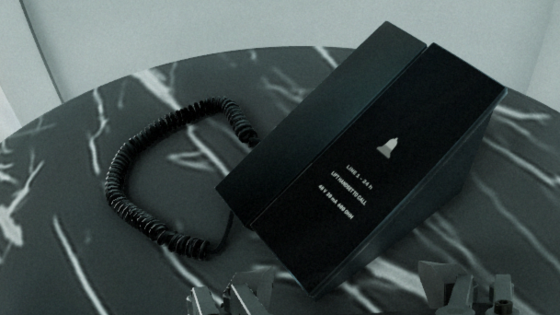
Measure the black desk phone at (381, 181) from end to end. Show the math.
Actual size: about 19.1 cm
Opposite edges: (289, 273), (488, 75)
Size in the image = sqrt((488 - 289)^2 + (273 - 75)^2) = 281 px
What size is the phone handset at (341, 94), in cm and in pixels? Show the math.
Actual size: about 19.0 cm
Opposite edges: (231, 211), (403, 30)
Size in the image = sqrt((403 - 231)^2 + (211 - 30)^2) = 250 px
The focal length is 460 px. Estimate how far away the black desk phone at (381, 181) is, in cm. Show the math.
Depth = focal length * actual size / size in the image = 460 * 19.1 / 281 = 31.3 cm
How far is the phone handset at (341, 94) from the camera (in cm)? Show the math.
Depth = focal length * actual size / size in the image = 460 * 19.0 / 250 = 35.0 cm
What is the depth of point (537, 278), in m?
0.30
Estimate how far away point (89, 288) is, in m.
0.30
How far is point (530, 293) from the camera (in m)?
0.30
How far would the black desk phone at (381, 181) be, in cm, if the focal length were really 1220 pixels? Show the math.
Depth = focal length * actual size / size in the image = 1220 * 19.1 / 281 = 82.9 cm
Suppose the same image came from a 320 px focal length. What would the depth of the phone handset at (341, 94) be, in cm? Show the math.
Depth = focal length * actual size / size in the image = 320 * 19.0 / 250 = 24.3 cm
